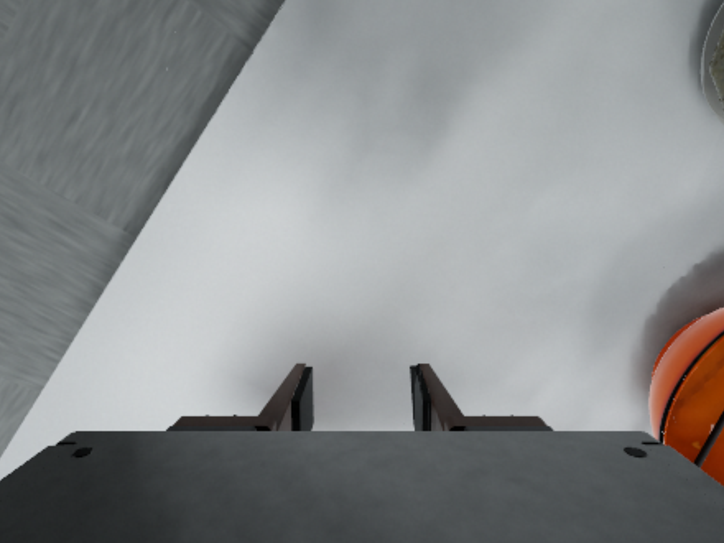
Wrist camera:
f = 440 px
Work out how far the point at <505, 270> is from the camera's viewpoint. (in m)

0.354

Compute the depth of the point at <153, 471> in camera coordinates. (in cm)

9.0

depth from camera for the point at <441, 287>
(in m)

0.349

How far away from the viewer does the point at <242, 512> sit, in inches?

3.1

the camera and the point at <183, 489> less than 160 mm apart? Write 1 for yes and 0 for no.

1

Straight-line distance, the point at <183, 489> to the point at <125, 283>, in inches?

10.2

